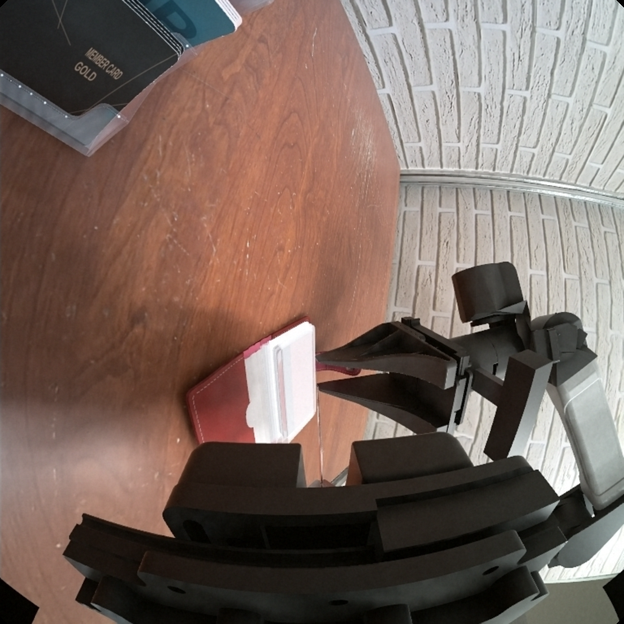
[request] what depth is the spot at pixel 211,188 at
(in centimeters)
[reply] I'd say 15.8 centimeters.
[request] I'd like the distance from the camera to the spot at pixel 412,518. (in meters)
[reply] Roughly 0.032 meters from the viewpoint.
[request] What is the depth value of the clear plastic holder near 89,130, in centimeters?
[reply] It's roughly 7.4 centimeters from the lens.
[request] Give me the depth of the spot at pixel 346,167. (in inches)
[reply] The depth is 13.6 inches.
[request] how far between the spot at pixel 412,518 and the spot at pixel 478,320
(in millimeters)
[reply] 291 millimeters or so.
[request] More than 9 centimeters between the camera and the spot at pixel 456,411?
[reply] yes
